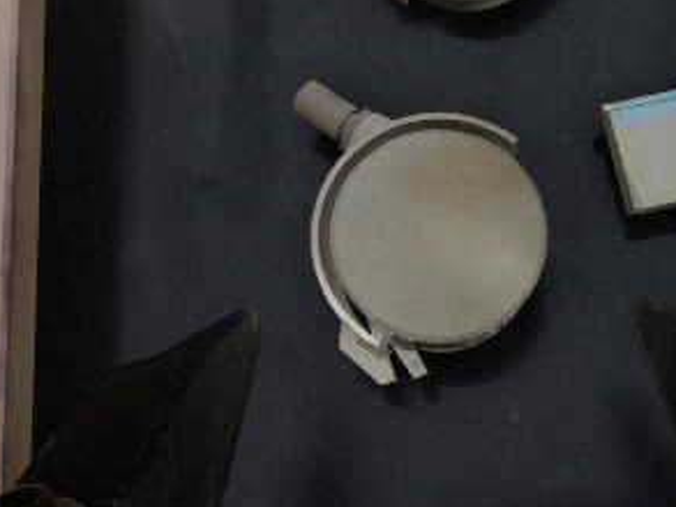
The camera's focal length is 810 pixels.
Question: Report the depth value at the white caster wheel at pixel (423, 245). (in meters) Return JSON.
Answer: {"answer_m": 0.154}

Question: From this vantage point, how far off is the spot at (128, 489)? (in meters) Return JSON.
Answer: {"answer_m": 0.078}

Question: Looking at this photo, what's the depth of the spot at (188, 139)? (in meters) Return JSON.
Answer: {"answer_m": 0.203}

